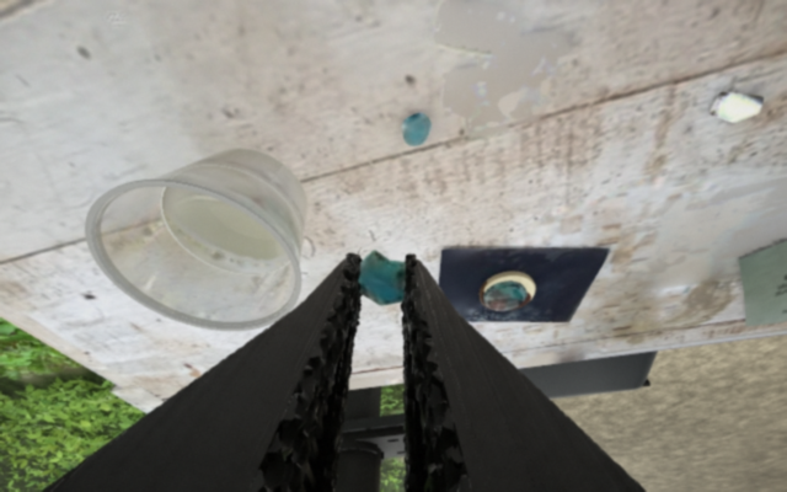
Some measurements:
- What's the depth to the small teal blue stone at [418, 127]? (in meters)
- Approximately 0.161 meters.
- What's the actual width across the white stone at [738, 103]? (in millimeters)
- Around 14 millimeters, I'd say.
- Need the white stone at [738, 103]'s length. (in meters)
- 0.023 meters, roughly.
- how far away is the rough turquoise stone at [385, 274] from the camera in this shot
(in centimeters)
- The depth is 9.5 centimeters.
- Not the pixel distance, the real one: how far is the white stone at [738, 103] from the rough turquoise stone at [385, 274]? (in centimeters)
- About 19.5 centimeters apart.
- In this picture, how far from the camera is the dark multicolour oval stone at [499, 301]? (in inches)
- I'd estimate 9.0 inches.
